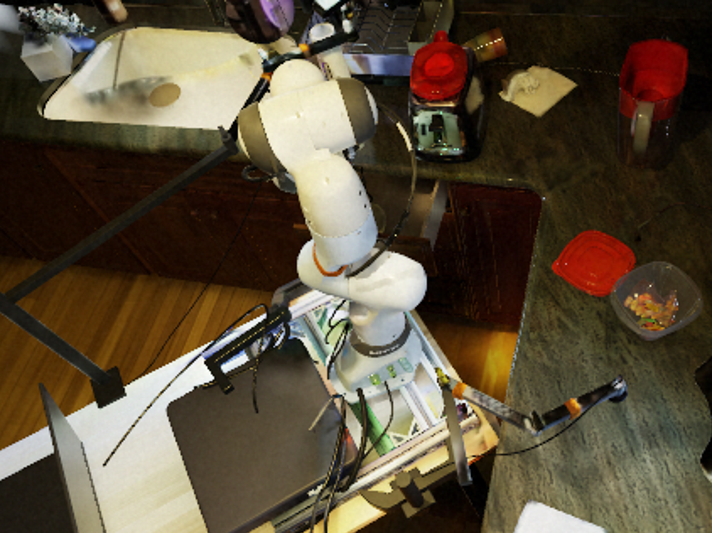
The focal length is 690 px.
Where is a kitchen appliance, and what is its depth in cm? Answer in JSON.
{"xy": [444, 122], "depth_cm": 167.1}
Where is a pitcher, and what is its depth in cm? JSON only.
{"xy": [648, 120], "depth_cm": 147.5}
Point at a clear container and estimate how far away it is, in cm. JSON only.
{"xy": [655, 272], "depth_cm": 146.8}
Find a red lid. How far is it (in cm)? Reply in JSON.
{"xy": [596, 255], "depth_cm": 157.0}
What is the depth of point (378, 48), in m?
2.01
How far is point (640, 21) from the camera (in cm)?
196.6
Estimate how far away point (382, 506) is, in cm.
142.2
